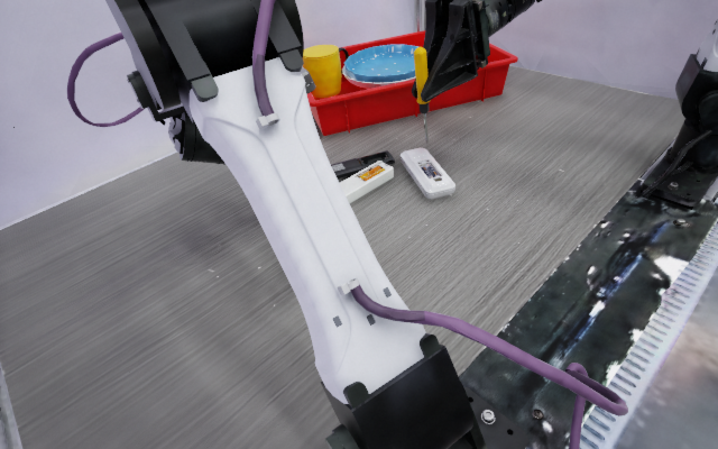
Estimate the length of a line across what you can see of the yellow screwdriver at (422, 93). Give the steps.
Physical size ≈ 14.1 cm
Endpoints: (419, 47), (426, 143)
Size in the image = √((426 − 419)² + (143 − 47)²) = 96 px
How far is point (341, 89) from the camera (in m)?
0.990
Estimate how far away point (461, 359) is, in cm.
42.1
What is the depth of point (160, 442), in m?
0.387
